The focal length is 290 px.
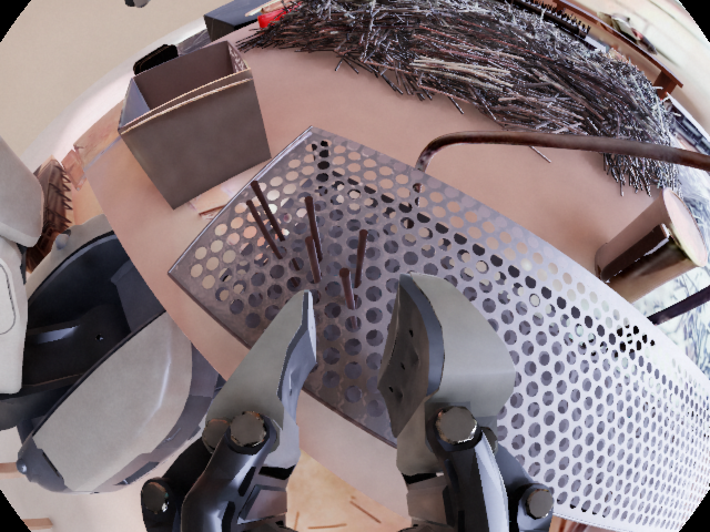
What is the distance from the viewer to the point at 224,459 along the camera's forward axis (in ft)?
0.138

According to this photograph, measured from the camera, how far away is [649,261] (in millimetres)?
161

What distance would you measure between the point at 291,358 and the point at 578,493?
0.562ft

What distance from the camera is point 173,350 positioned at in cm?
41.4

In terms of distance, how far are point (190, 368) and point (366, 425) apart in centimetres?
46.4

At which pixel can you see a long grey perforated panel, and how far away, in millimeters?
(557, 401), 112 millimeters

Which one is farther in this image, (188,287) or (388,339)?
(188,287)

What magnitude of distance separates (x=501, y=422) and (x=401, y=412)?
0.069m

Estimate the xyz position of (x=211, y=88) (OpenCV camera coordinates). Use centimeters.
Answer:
(-12.1, -15.0, 19.0)

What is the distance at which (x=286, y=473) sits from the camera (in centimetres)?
6.6

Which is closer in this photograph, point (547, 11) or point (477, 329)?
point (477, 329)

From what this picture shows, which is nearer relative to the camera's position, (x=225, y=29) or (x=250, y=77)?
(x=250, y=77)

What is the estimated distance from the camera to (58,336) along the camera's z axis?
0.396 m

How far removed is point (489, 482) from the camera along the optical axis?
0.035 m

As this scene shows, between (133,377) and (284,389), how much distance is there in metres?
0.478

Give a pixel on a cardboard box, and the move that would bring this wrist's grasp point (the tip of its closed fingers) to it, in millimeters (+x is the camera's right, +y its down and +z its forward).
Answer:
(183,132), offset (-150, -129, 109)

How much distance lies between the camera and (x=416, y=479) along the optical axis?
0.070 meters

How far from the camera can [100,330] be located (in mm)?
463

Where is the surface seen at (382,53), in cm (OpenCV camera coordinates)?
(4.1, -31.8, 35.0)

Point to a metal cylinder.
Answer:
(625, 272)
